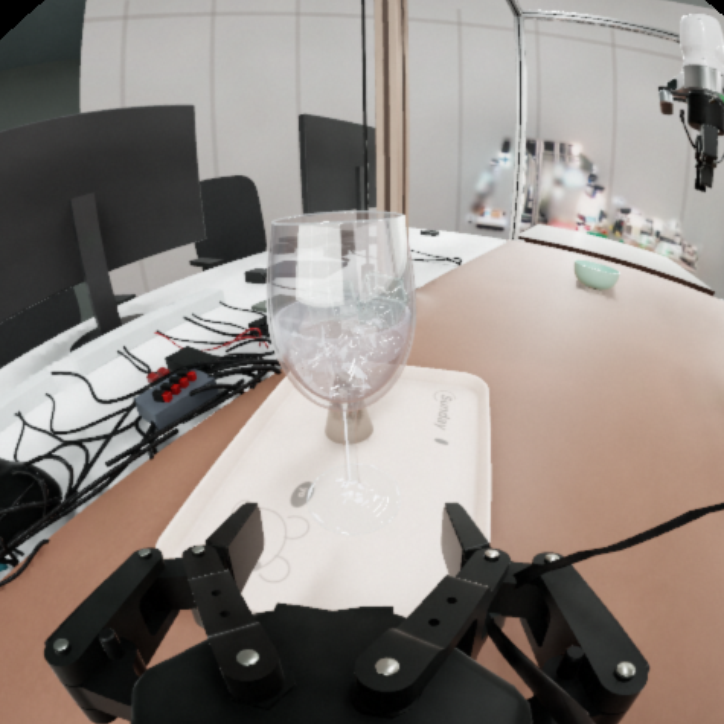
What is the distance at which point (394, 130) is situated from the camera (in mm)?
474

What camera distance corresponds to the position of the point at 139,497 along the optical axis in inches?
10.21

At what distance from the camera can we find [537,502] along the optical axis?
246mm

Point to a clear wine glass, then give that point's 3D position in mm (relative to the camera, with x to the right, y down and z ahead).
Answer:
(351, 272), at (-4, -37, 146)

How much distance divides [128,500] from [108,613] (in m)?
0.24

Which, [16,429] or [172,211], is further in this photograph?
[172,211]

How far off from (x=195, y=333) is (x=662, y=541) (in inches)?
27.63

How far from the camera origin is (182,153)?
0.67m

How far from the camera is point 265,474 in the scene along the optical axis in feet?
0.93

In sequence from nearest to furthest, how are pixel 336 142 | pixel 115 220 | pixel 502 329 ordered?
pixel 502 329
pixel 115 220
pixel 336 142

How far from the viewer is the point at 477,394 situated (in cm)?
37.5

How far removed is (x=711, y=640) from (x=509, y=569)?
0.23m

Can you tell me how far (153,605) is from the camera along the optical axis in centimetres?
8.6

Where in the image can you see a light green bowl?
(589, 273)

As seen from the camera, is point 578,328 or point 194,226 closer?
point 578,328

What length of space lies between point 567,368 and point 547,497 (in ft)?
0.83

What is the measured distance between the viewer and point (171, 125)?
62.0 centimetres

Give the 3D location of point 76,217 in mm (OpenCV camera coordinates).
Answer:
(-532, -292, 501)

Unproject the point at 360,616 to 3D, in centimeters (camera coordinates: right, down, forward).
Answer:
(-0.1, 6.1, 7.2)
